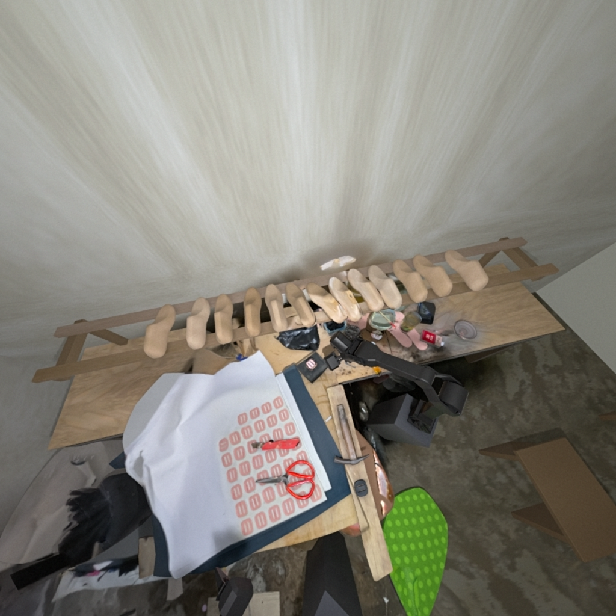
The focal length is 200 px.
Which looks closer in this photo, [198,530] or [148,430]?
[198,530]

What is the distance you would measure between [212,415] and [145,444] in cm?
27.2

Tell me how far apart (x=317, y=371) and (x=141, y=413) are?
0.783m

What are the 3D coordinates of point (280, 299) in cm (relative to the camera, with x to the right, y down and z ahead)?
(-11.0, -3.2, 79.9)

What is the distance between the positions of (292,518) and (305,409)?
33.5cm

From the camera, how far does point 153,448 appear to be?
2.566ft

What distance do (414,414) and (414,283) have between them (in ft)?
1.575

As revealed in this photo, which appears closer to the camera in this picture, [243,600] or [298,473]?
[243,600]

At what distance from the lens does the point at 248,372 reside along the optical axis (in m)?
0.913

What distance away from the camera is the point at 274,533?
67.5cm

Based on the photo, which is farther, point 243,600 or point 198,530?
point 198,530

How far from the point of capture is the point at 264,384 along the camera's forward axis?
0.898 metres

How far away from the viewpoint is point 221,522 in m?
0.700

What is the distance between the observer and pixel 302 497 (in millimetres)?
690

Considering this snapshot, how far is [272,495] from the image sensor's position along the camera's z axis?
0.710m

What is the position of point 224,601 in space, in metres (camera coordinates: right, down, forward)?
(-0.161, 0.565, 0.384)

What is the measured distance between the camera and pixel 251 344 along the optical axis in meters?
1.004
